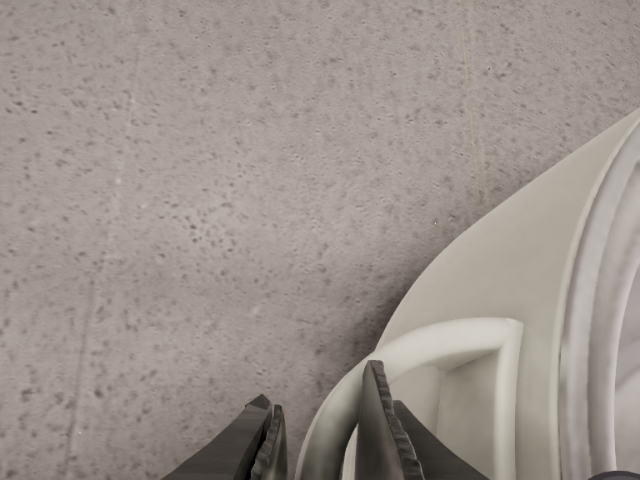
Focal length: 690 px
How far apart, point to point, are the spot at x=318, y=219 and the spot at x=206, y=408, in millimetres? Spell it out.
Eighty-seven millimetres.
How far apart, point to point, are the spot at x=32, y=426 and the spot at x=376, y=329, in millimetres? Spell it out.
One hundred twenty-five millimetres.
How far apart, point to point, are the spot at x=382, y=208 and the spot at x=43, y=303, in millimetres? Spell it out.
One hundred thirty-six millimetres.
